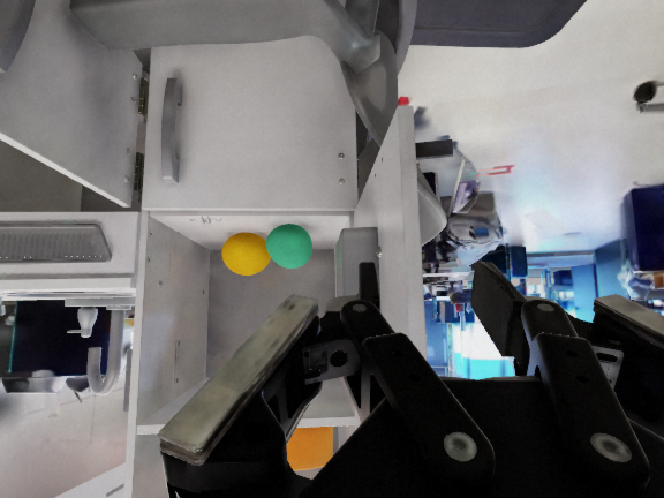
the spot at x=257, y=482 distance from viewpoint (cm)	7.1
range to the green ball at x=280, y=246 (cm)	47.6
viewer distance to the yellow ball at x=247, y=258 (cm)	52.5
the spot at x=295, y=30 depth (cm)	35.0
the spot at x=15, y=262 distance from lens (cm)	41.1
